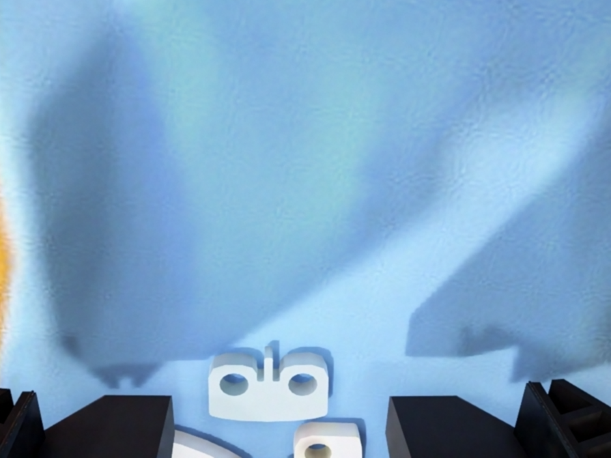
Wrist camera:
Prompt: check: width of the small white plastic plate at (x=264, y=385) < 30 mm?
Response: yes

